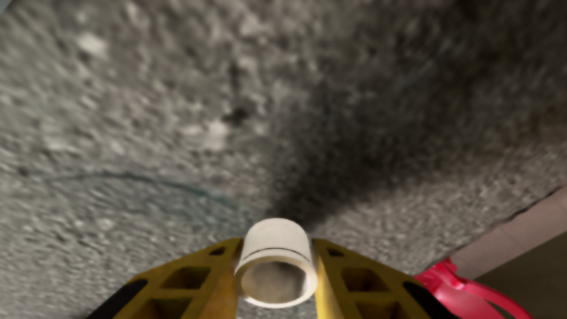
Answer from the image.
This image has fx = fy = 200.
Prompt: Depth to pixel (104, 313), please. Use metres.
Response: Looks like 0.046 m.

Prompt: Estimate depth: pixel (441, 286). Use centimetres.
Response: Somewhere near 89.4 cm.

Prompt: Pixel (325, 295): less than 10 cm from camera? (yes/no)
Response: yes

